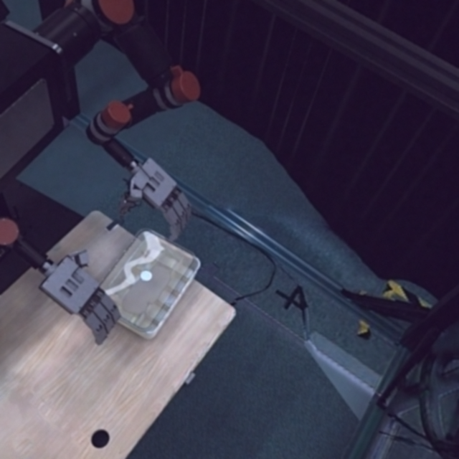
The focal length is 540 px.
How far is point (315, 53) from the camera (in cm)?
226.6
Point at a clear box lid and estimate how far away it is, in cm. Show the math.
Position in the image: (149, 291)
Edge pixels: (116, 259), (172, 297)
Size in pixels = √((172 − 116)² + (297 − 259)²) = 68 px
True size ≈ 21.1 cm
Distance from the camera = focal length × true size ÷ size in pixels = 540 × 21.1 ÷ 68 = 167.6 cm
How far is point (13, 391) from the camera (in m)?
1.513
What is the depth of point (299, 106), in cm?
253.5
